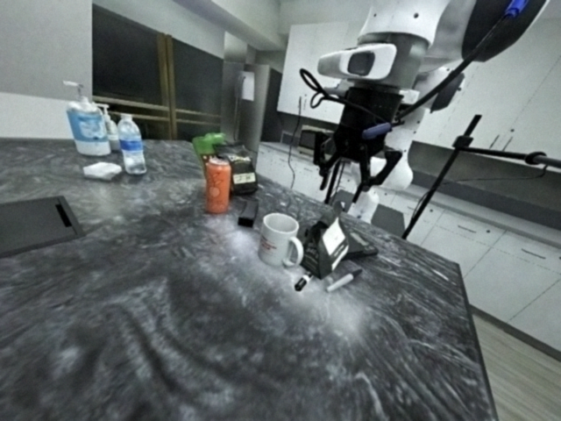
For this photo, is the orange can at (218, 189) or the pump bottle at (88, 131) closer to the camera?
orange can
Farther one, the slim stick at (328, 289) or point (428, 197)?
point (428, 197)
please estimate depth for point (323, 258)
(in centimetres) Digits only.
38.2
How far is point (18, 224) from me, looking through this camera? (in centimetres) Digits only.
38.8
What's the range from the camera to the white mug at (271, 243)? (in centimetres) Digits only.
39.8
